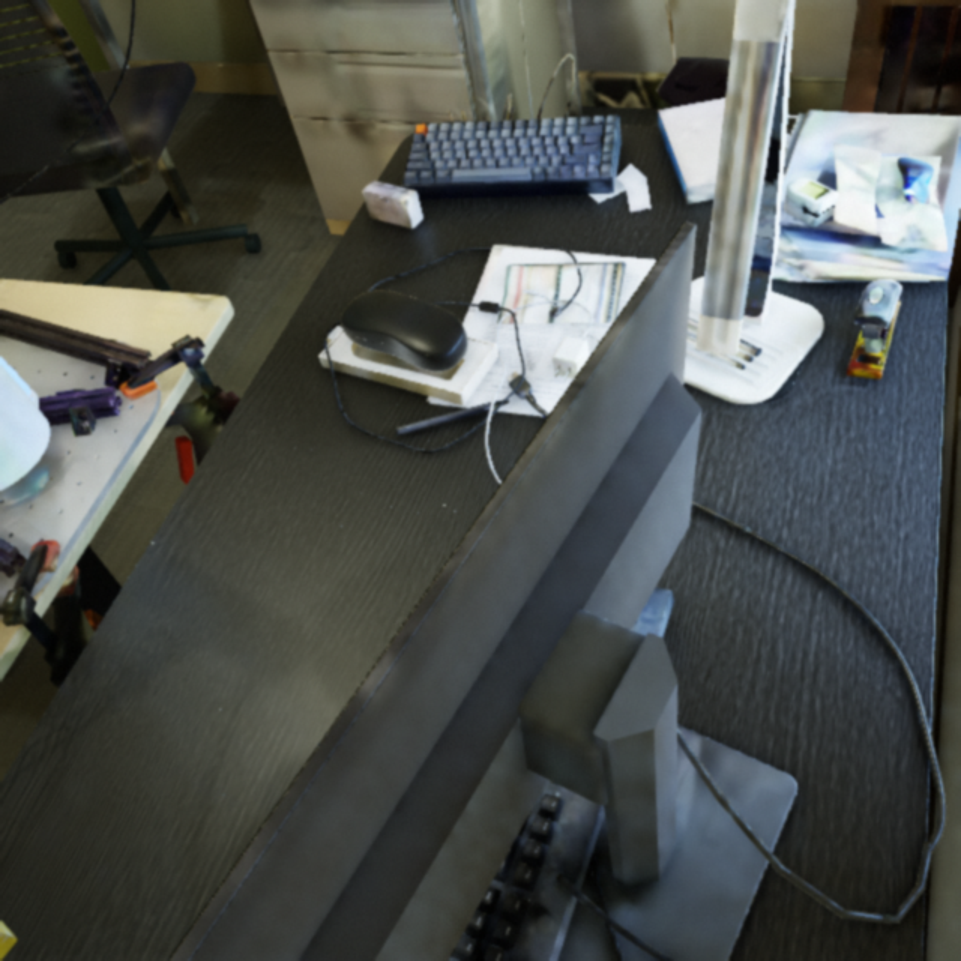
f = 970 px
<question>10 centimeters of clearance, enough for the black rounded block at pixel <392, 331>? Return a boolean.</question>
<answer>true</answer>
<question>how big is the blue grey keyboard at pixel <551, 141> lengthwise
Measure in cm. Leave out the unit.</question>
<answer>30.6</answer>
<question>Which is farther away in this picture, the black rounded block at pixel <392, 331> or the blue grey keyboard at pixel <551, 141>?</question>
<answer>blue grey keyboard</answer>
<question>Which sits in front relative to the camera, the black swivel chair at pixel <128, 155> or the desk lamp at pixel <762, 47>?</question>
<answer>desk lamp</answer>
